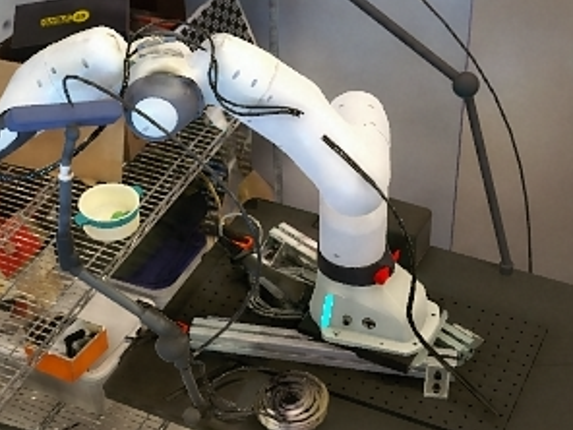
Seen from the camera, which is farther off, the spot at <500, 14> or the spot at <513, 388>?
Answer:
The spot at <500, 14>, by depth.
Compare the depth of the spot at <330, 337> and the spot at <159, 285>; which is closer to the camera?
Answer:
The closer one is the spot at <330, 337>.
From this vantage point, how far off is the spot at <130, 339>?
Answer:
The camera is 7.3 ft from the spot at <130, 339>.
